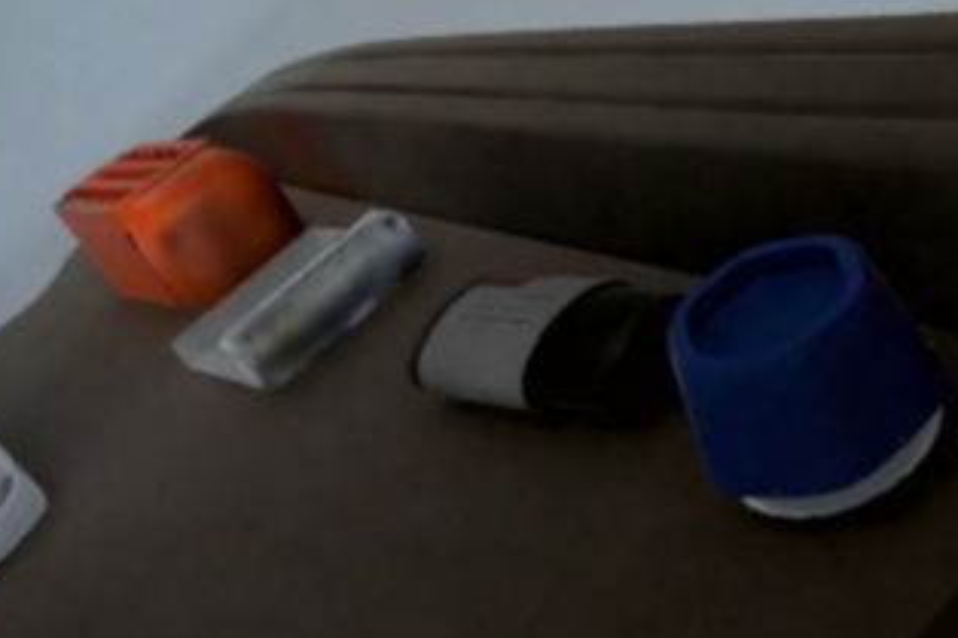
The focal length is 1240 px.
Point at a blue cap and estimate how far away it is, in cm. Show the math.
Pixel: (782, 435)
Endpoints: (766, 244), (854, 506)
Apparent size = √((854 - 766)² + (506 - 244)²) = 276 px
Real size ≈ 3.3 cm
Distance from the camera = focal length × real size / apparent size = 1240 × 3.3 / 276 = 14.8 cm
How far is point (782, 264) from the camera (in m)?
0.152
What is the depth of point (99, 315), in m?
0.363
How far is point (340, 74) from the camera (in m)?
0.330
